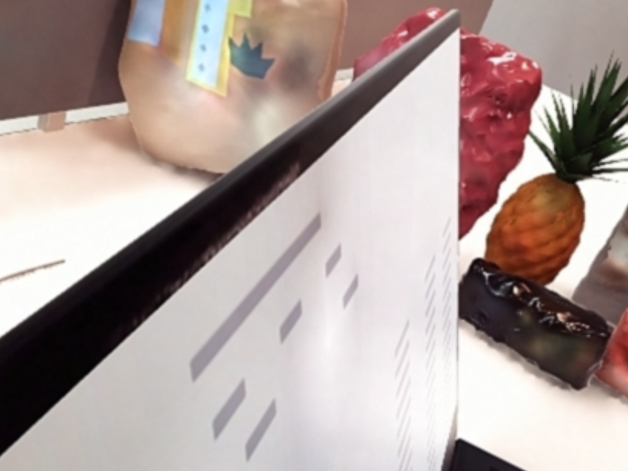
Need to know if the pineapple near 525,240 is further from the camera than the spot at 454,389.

yes

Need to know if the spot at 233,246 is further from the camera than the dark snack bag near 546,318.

no

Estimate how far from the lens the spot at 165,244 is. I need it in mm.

98 mm

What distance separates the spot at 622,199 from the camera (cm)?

106.8 cm

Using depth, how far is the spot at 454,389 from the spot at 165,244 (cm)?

35.5 cm

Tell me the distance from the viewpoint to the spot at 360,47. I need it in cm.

110.5 cm

